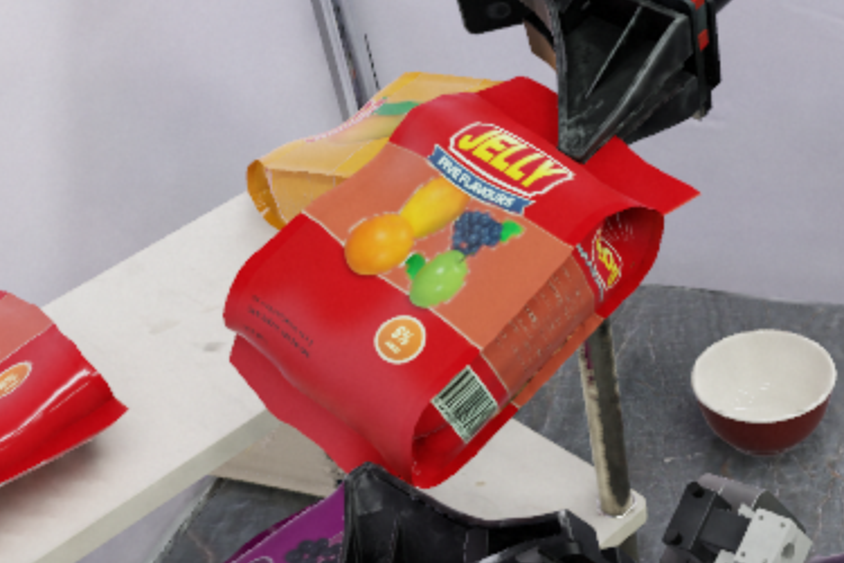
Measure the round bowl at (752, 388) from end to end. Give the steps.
True size ≈ 11.0 cm
Edge pixels: (693, 392), (832, 392)
Size in pixels = 832 − 693 = 139 px
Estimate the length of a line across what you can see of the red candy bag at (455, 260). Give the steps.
True size ≈ 16.1 cm
Edge pixels: (294, 427), (560, 152)
Size in pixels = √((560 − 294)² + (427 − 152)²) = 383 px
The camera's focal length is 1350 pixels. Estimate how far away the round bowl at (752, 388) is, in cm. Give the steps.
Depth = focal length × true size ÷ size in pixels = 1350 × 11.0 ÷ 139 = 106.8 cm
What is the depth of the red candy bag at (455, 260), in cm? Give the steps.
Depth = focal length × true size ÷ size in pixels = 1350 × 16.1 ÷ 383 = 56.7 cm
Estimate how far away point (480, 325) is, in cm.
52.3
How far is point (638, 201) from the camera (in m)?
0.56
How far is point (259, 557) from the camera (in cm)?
96.1
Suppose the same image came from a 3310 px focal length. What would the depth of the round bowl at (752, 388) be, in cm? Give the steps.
Depth = focal length × true size ÷ size in pixels = 3310 × 11.0 ÷ 139 = 261.9 cm
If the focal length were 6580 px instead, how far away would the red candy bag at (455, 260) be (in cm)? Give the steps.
Depth = focal length × true size ÷ size in pixels = 6580 × 16.1 ÷ 383 = 276.6 cm
